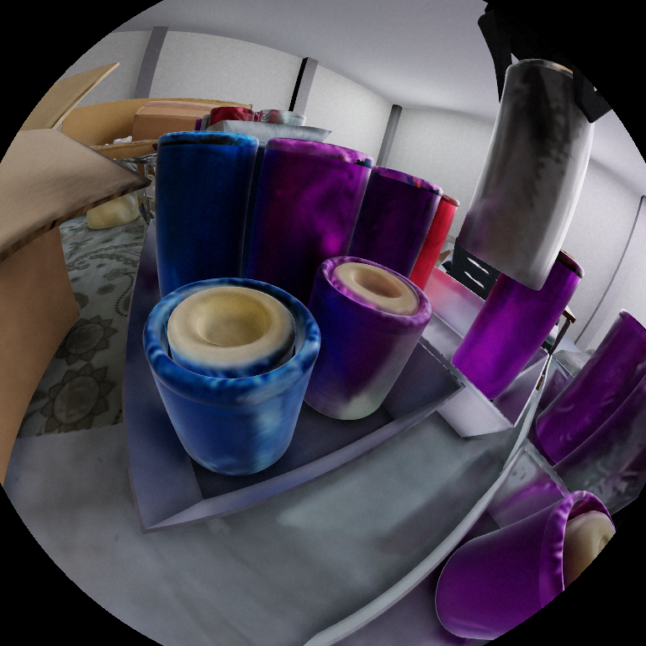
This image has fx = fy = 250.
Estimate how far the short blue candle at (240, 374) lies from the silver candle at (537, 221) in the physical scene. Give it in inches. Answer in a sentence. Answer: Taking depth into account, the silver candle at (537, 221) and the short blue candle at (240, 374) are 4.6 inches apart.
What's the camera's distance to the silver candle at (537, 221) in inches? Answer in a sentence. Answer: From the lens, the silver candle at (537, 221) is about 2.6 inches away.
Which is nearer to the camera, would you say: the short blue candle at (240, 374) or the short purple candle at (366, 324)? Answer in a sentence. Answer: Of the short blue candle at (240, 374) and the short purple candle at (366, 324), the one in front from the camera's view is the short blue candle.
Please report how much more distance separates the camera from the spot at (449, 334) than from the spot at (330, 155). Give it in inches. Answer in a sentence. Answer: Along the optical axis, the spot at (449, 334) is offset behind the spot at (330, 155) by 4.8 inches.
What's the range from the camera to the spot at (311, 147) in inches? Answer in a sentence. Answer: Measured from the camera, the spot at (311, 147) is 3.0 inches away.
